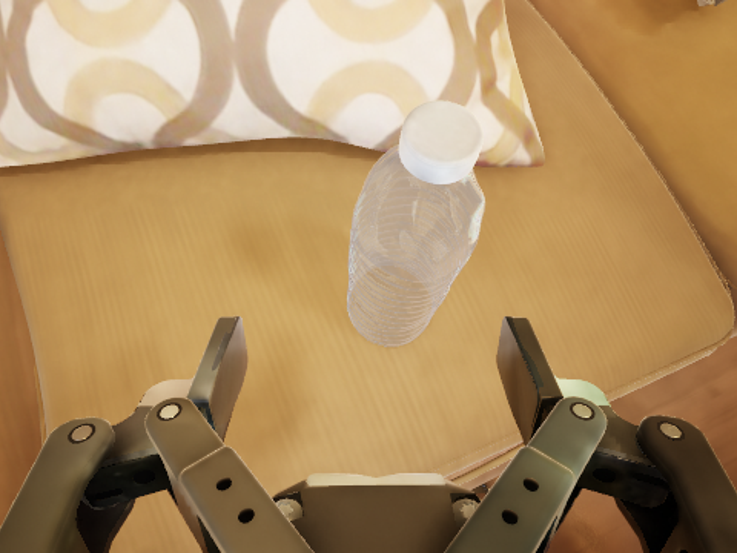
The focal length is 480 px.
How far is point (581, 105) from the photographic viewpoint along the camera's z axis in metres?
0.439

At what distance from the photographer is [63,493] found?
0.098 metres

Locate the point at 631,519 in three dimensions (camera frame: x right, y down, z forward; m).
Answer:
(0.065, 0.060, 0.118)

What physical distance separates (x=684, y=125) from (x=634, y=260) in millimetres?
162

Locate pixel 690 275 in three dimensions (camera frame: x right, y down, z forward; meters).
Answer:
(0.265, -0.001, 0.397)

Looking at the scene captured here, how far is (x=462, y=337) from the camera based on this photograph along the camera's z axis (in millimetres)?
341

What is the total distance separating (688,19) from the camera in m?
0.496

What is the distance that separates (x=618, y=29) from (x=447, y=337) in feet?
1.292

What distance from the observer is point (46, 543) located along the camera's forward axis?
9.0cm

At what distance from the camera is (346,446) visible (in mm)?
318

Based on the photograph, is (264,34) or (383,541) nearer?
(383,541)

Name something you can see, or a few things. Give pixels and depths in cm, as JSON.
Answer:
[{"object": "plastic water bottle", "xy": [390, 220], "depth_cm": 19.7}]

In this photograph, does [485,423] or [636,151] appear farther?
[636,151]

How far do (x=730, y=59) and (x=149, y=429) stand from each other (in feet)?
1.963

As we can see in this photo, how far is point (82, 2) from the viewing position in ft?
0.989

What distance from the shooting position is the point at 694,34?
0.488 m

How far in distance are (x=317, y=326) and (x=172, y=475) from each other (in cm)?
23.2

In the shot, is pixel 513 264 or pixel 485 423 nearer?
pixel 485 423
